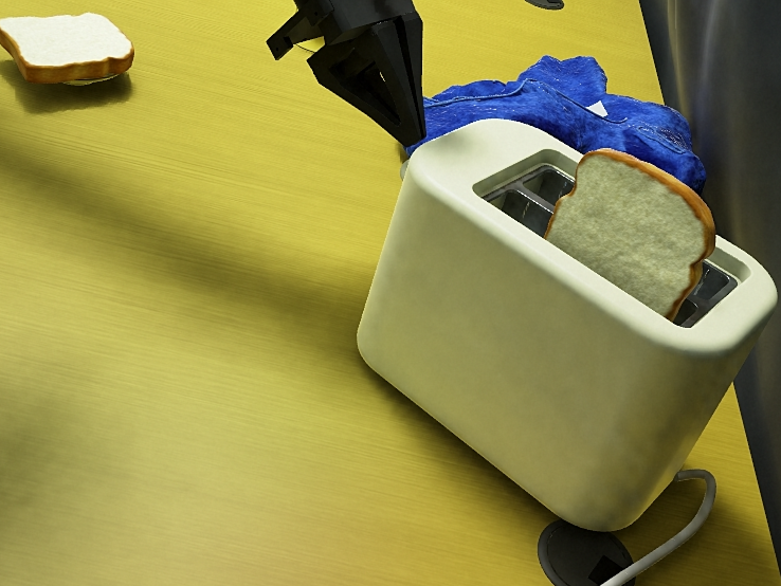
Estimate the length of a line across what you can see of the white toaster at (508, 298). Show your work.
Physical size ≈ 21.8 cm
Edge pixels: (389, 227), (710, 418)
Size in pixels = √((710 - 389)² + (418 - 227)²) = 374 px
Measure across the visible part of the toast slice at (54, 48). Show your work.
Physical size ≈ 10.4 cm
Edge pixels: (8, 51), (132, 44)
Size in pixels = √((132 - 8)² + (51 - 44)²) = 124 px
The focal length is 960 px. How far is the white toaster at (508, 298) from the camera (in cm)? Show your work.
Depth = focal length × physical size / size in pixels = 960 × 21.8 / 374 = 56.0 cm
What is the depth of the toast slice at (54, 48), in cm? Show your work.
Depth = focal length × physical size / size in pixels = 960 × 10.4 / 124 = 80.5 cm
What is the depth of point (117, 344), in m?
0.634
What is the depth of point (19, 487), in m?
0.536
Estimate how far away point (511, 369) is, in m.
0.570
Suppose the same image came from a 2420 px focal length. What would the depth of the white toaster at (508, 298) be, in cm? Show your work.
Depth = focal length × physical size / size in pixels = 2420 × 21.8 / 374 = 141.1 cm
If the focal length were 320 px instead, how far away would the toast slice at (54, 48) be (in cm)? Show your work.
Depth = focal length × physical size / size in pixels = 320 × 10.4 / 124 = 26.8 cm
